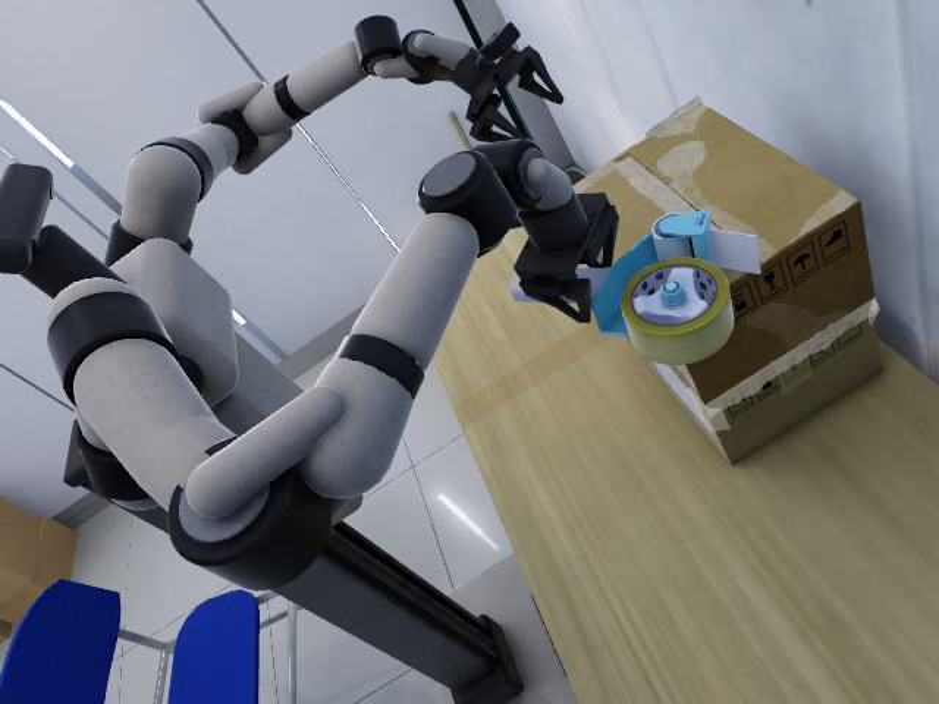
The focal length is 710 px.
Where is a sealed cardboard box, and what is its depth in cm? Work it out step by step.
Location: (813, 367)
Endpoints: (683, 408), (881, 364)
Apparent size = sqrt((881 - 683)**2 + (408 - 364)**2) = 203 px
Physical size ~ 26.0 cm
Distance = focal length * physical size / apparent size = 710 * 26.0 / 203 = 90.9 cm
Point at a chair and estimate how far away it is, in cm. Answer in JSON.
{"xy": [38, 662], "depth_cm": 149.7}
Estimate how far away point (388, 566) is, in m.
1.246
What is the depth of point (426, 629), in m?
1.263
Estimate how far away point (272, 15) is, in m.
2.056
